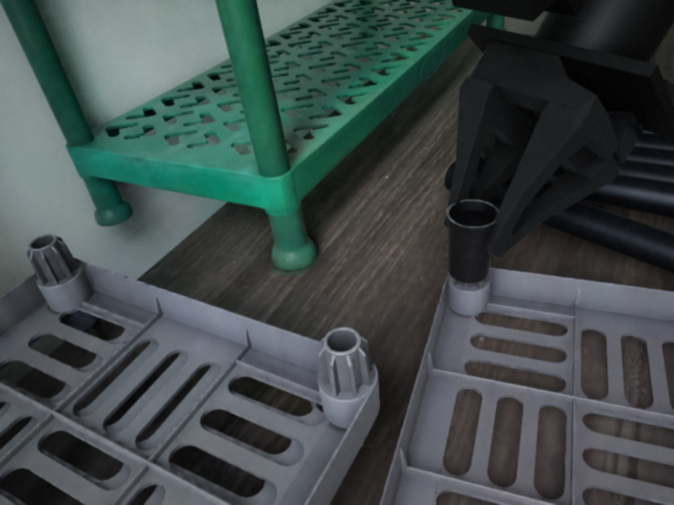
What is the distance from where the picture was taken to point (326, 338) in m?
0.206

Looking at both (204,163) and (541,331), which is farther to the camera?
(204,163)

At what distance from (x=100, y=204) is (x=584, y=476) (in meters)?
0.389

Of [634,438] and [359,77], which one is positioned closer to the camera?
[634,438]

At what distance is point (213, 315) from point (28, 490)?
0.392 feet

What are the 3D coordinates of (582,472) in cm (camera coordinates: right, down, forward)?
(10.5, 9.4, 23.4)

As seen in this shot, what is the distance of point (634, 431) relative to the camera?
0.820 feet

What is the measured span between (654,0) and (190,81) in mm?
389

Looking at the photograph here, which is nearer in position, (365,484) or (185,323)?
(365,484)

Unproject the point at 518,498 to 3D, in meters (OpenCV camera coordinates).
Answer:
(0.075, 0.102, 0.225)

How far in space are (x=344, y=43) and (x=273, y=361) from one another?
1.316ft

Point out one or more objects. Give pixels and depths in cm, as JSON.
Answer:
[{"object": "short dark foot tube", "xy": [464, 262], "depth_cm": 29.3}, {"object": "green plastic shelf rack", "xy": [174, 167], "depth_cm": 37.0}, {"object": "gray perforated shelf panel", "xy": [439, 363], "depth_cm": 28.9}]

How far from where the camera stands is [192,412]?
0.231m

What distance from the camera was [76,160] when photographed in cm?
42.0

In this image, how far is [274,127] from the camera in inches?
12.40

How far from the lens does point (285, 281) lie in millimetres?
361

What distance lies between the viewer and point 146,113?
0.484m

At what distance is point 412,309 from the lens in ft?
1.076
